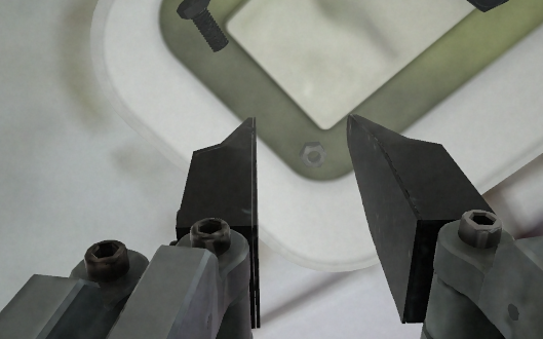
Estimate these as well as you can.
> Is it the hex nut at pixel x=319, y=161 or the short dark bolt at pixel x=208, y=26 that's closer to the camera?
the short dark bolt
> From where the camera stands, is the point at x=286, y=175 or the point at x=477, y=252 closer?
the point at x=477, y=252
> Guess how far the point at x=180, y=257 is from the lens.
about 0.054 metres
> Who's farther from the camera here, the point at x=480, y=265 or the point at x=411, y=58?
the point at x=411, y=58
